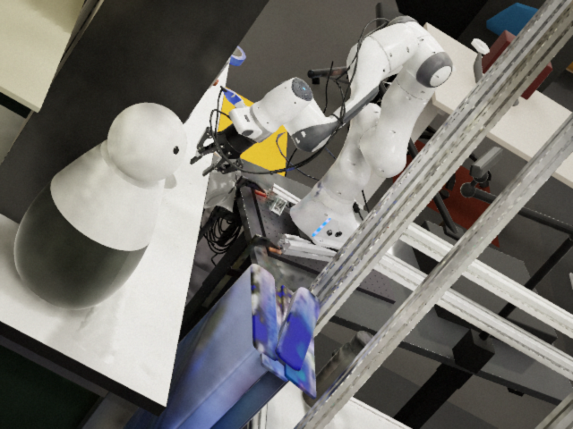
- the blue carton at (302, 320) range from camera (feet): 11.0
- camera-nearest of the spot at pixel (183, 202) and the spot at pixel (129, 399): spot at pixel (129, 399)
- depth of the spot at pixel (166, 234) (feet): 11.9
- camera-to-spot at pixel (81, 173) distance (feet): 9.9
